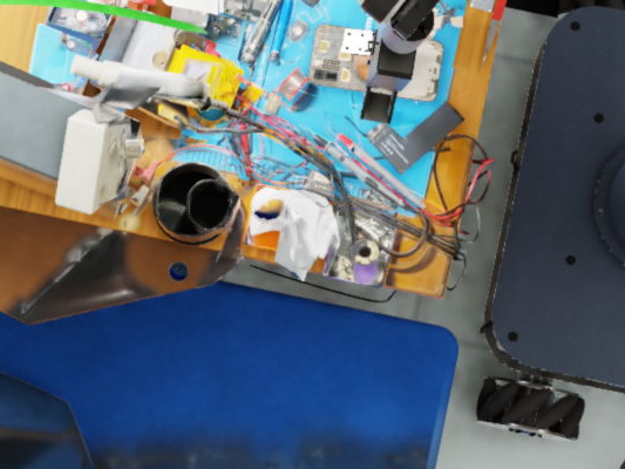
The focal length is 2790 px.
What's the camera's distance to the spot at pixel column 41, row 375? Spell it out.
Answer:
three hundred forty-seven centimetres
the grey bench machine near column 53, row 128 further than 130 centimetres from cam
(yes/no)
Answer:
yes
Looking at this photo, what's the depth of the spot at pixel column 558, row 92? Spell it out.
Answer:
three hundred sixty centimetres
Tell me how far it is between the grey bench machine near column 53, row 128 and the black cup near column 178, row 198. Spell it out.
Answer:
twenty-six centimetres
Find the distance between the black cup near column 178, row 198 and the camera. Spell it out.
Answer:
three hundred twenty-four centimetres
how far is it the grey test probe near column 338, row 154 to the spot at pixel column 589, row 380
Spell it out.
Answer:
sixty-four centimetres
